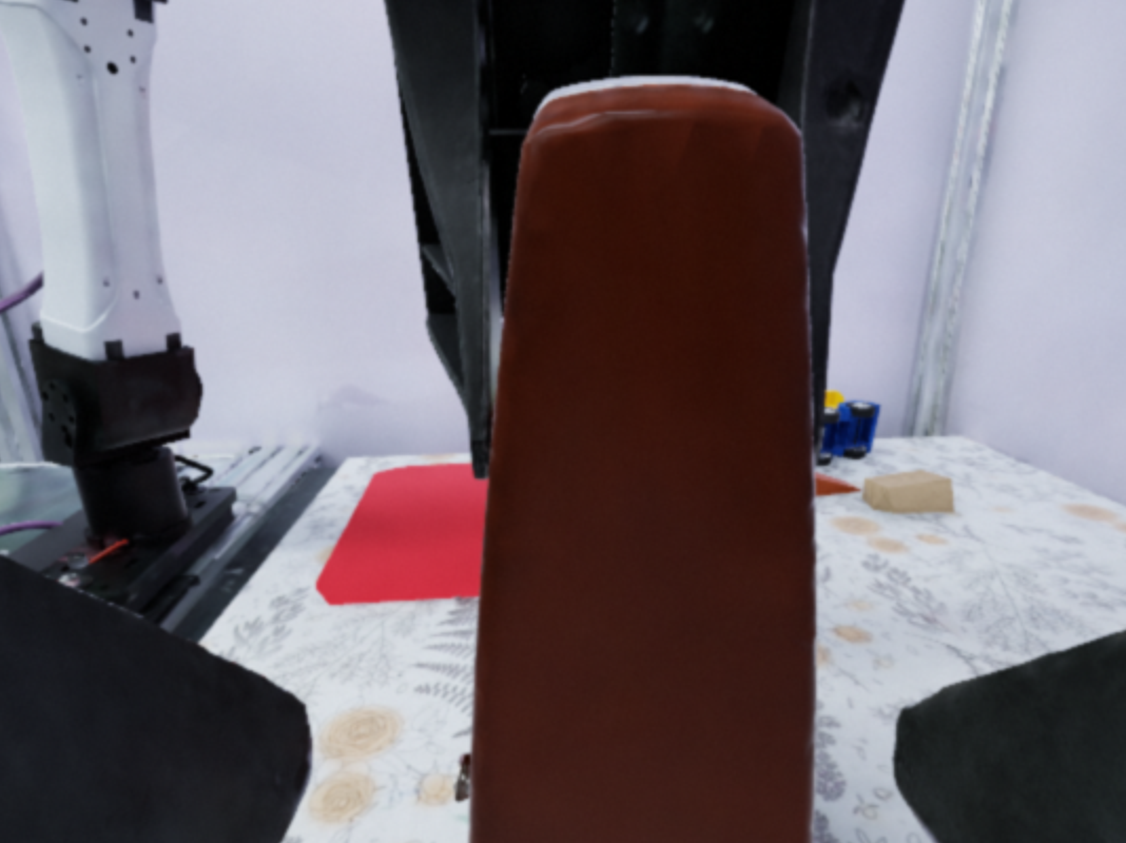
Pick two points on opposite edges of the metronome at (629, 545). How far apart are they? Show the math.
Actual span ~ 5.7 cm
Endpoints: (483, 545), (816, 545)
Apparent span = 816 - 483 = 333 px
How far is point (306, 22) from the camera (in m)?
0.660
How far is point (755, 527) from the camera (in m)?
0.115
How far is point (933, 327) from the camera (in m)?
0.783
